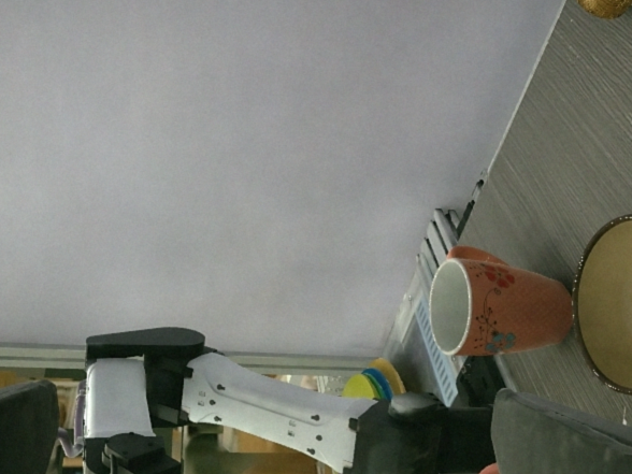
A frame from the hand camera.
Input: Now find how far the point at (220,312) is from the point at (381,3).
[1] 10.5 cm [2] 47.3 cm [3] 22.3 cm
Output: [2] 47.3 cm
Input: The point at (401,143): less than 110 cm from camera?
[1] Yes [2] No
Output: [1] Yes
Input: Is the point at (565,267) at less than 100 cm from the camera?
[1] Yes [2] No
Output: [1] Yes
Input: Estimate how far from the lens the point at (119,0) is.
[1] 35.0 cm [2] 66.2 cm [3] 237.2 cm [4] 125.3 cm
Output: [2] 66.2 cm
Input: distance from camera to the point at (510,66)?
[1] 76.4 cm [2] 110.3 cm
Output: [1] 76.4 cm
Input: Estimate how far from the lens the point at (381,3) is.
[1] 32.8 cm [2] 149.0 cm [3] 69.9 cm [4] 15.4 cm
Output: [3] 69.9 cm
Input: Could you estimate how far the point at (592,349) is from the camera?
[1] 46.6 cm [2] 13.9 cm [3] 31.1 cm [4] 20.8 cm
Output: [1] 46.6 cm
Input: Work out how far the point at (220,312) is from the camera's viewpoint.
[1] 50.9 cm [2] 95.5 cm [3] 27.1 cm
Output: [2] 95.5 cm
